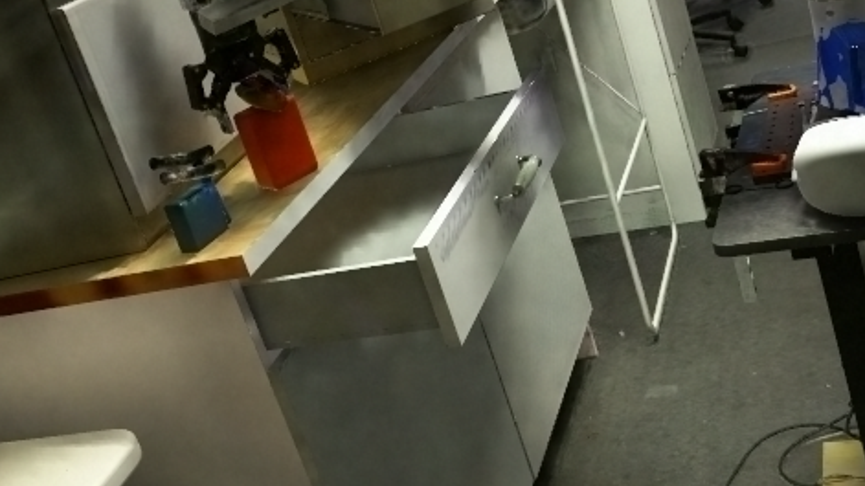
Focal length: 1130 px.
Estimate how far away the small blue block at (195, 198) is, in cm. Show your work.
Real span ≈ 7.2 cm
Opposite edges: (163, 209), (218, 191)
Span in the image = sqrt((218 - 163)^2 + (209 - 191)^2) = 58 px
Distance = focal length * real span / span in the image = 1130 * 7.2 / 58 = 140.3 cm
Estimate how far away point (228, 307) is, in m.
1.323
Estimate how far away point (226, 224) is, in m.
1.366
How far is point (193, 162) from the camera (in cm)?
134.9
